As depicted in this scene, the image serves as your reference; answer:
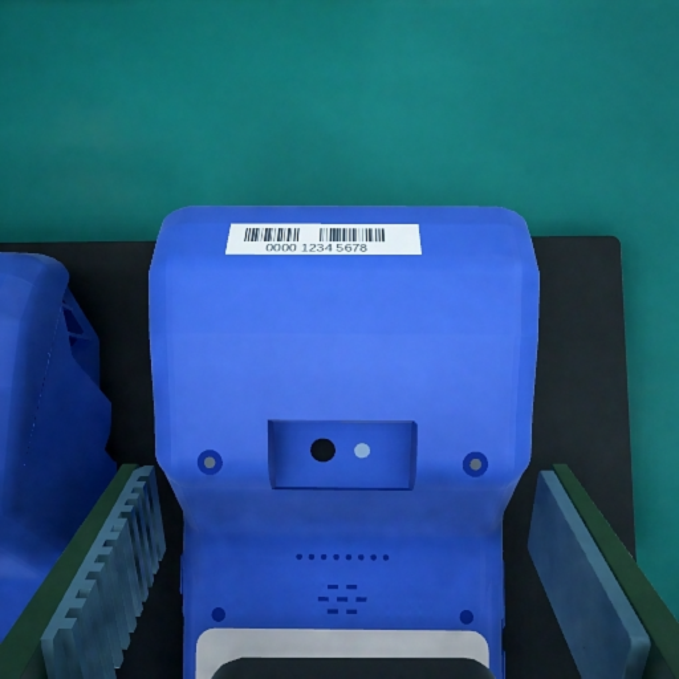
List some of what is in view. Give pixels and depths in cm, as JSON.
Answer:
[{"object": "blue payment terminal", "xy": [370, 511], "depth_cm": 12.5}]

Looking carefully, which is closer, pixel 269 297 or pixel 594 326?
pixel 269 297

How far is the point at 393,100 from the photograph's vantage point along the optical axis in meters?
0.178

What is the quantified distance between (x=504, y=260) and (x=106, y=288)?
112 mm

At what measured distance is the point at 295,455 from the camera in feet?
0.379

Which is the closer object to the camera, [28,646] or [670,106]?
[28,646]

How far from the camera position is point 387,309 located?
111mm

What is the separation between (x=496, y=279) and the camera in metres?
0.112

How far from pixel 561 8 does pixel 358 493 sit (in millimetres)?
161

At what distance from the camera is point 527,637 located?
15.7cm

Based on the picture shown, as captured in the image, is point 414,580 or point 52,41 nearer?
point 414,580

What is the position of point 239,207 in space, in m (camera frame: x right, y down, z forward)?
(-0.021, -0.028, 0.124)

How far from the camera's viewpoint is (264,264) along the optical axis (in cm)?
11.3

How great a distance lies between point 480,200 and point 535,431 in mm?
70

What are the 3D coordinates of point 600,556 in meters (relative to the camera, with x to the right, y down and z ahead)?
(0.048, 0.040, 0.107)

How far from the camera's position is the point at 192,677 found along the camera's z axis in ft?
0.458

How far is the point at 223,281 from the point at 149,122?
9.4cm

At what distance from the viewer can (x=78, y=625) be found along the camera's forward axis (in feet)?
0.314
